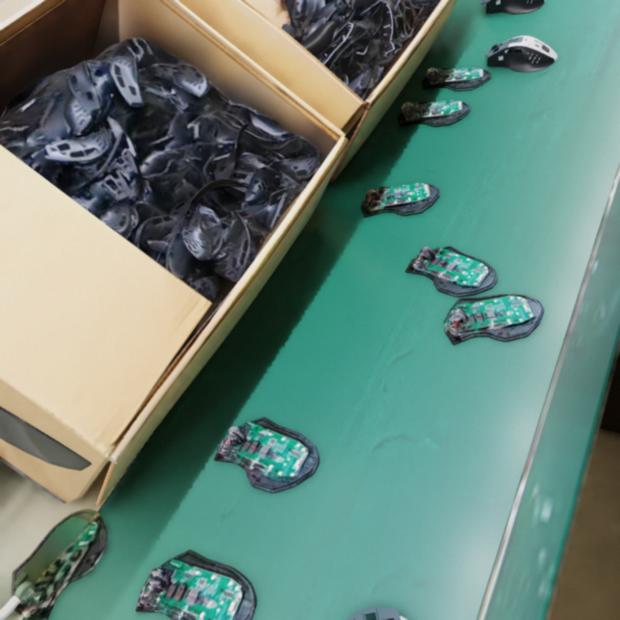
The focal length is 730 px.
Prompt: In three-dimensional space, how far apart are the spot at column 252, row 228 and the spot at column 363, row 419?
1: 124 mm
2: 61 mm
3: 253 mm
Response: 3

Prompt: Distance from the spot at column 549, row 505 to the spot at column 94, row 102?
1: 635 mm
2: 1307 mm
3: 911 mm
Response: 1

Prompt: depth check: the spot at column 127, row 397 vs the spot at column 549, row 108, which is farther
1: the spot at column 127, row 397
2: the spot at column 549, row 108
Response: 2

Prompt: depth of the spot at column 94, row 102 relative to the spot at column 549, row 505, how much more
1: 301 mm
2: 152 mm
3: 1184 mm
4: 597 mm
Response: 2

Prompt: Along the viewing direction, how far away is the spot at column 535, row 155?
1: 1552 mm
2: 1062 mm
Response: 2

